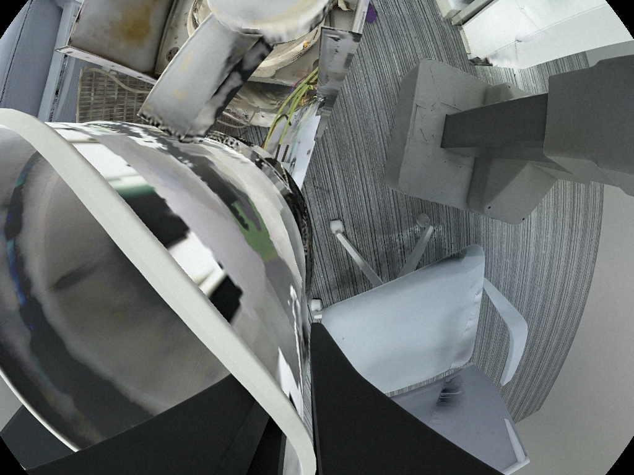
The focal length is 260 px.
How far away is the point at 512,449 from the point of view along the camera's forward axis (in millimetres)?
431

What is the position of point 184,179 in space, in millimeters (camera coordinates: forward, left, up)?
(45, 26, 11)

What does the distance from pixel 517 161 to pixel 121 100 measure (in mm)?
944

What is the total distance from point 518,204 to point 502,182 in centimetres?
11.3

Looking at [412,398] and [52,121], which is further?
[412,398]

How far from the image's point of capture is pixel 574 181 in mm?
474

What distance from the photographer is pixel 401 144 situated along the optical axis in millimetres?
800

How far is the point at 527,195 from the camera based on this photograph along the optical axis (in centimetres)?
62.9

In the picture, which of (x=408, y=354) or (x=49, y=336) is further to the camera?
(x=408, y=354)

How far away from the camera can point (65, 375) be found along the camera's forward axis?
0.256 ft

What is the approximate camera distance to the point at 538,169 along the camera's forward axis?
551mm

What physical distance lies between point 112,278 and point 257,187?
0.151 metres

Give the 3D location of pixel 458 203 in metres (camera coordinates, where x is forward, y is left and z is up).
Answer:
(0.815, -0.502, 0.122)

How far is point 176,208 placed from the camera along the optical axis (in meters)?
0.036

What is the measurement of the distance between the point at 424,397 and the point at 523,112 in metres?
0.902

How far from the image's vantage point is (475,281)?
66.0 centimetres

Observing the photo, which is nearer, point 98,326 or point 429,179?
point 98,326
